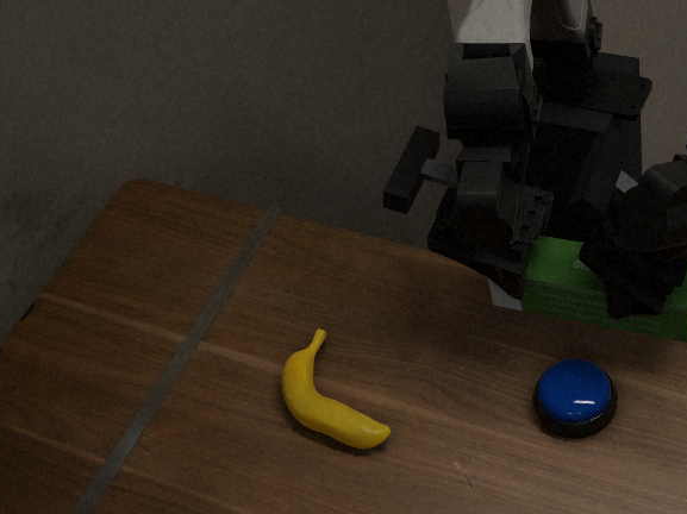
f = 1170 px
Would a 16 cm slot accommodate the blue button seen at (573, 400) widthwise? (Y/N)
Y.
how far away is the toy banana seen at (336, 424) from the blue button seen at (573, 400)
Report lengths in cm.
25 cm.
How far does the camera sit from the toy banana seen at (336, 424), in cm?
122 cm.
